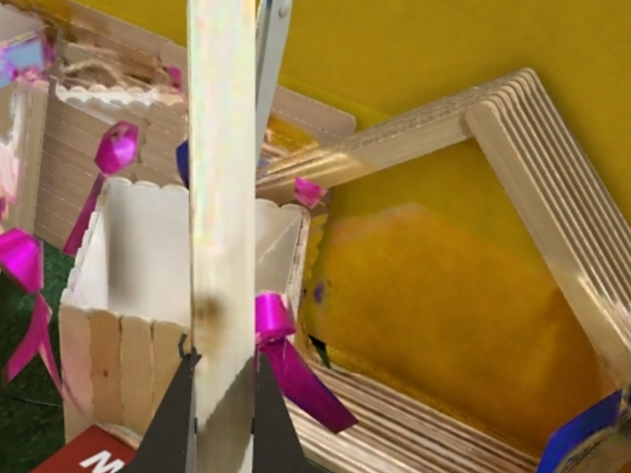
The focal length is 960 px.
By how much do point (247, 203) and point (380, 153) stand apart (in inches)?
7.67

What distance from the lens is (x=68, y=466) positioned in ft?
0.977

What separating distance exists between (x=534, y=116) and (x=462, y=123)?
0.028m

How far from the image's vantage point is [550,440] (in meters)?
0.335

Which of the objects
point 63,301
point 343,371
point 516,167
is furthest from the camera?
point 343,371

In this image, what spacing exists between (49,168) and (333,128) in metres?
0.172

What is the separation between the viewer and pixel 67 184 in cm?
48.6

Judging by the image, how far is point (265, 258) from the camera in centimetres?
34.6

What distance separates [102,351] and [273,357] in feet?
0.180

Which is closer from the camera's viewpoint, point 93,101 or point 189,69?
point 189,69

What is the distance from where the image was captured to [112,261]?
1.185ft

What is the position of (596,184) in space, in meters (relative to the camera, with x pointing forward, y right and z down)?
(0.346, 0.098, -0.019)

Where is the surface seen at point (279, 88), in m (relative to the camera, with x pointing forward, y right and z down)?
(0.407, -0.016, -0.063)

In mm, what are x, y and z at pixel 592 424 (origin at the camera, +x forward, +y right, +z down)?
(325, 90, 61)

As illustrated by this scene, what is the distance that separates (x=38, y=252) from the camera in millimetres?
283

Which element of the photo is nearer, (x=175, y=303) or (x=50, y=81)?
(x=175, y=303)

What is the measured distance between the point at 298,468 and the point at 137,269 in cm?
24.2

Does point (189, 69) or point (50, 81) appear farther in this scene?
point (50, 81)

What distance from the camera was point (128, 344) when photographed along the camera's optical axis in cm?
29.1

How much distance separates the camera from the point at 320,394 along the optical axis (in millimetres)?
295

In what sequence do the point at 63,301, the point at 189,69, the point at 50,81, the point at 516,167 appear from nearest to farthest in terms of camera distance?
the point at 189,69 < the point at 63,301 < the point at 516,167 < the point at 50,81

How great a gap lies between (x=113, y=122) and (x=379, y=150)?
6.83 inches

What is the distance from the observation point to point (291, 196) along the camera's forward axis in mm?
362
